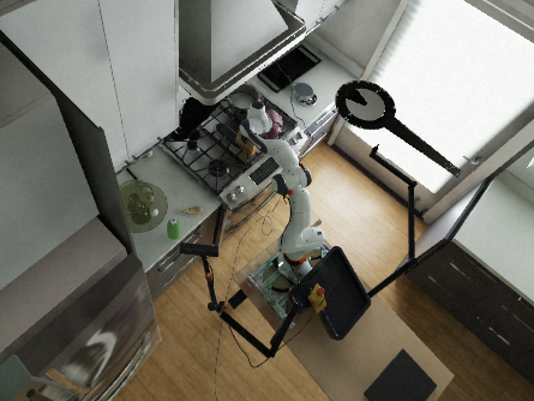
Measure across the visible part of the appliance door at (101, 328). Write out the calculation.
Physical span ≈ 48.7 cm
Endpoints: (43, 379), (148, 289)
Span in the image = √((148 − 43)² + (379 − 289)²) = 138 px
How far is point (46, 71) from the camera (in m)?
1.367
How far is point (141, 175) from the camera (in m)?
2.670
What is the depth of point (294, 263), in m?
2.471
